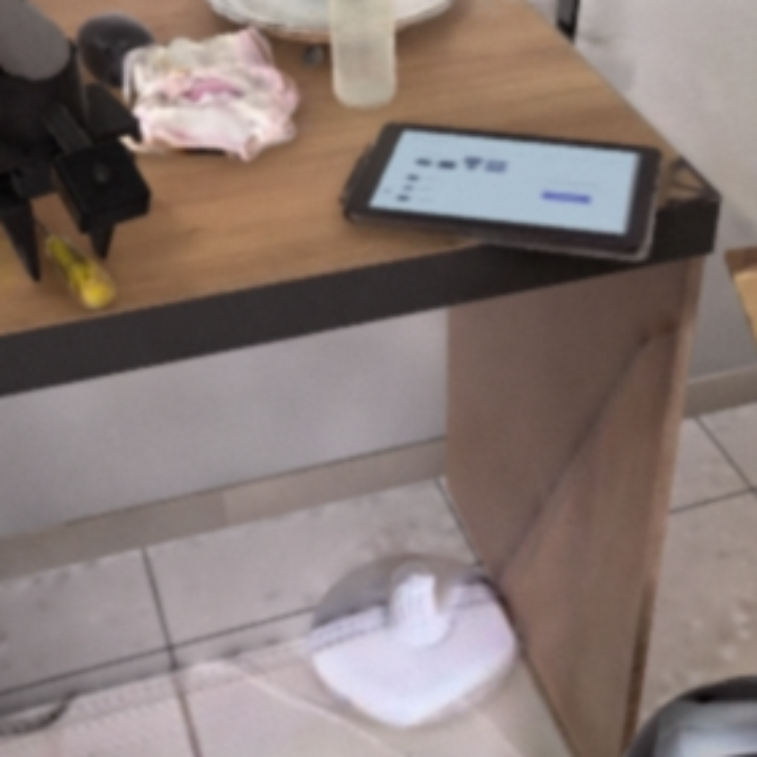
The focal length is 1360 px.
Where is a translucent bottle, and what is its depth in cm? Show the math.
Position in the image: (371, 65)
Edge pixels: (330, 14), (394, 11)
Size in pixels = sqrt((394 - 330)^2 + (14 - 11)^2) = 64 px
Physical size: about 4.8 cm
Depth = focal length * physical size / size in pixels = 1360 * 4.8 / 64 = 102.0 cm
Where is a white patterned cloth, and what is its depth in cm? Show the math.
Position in the image: (183, 95)
Edge pixels: (123, 89), (297, 95)
Size in pixels = sqrt((297 - 123)^2 + (95 - 89)^2) = 174 px
Physical size: about 13.1 cm
Depth = focal length * physical size / size in pixels = 1360 * 13.1 / 174 = 102.4 cm
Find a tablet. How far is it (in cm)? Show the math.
Position in the image: (401, 189)
Edge pixels: (352, 169), (654, 205)
Size in pixels = sqrt((654 - 352)^2 + (205 - 169)^2) = 304 px
Physical size: about 21.6 cm
Depth = focal length * physical size / size in pixels = 1360 * 21.6 / 304 = 96.6 cm
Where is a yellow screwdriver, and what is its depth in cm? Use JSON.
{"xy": [84, 269], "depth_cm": 83.7}
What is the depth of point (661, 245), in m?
0.969
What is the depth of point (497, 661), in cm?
155.3
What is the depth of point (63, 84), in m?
0.769
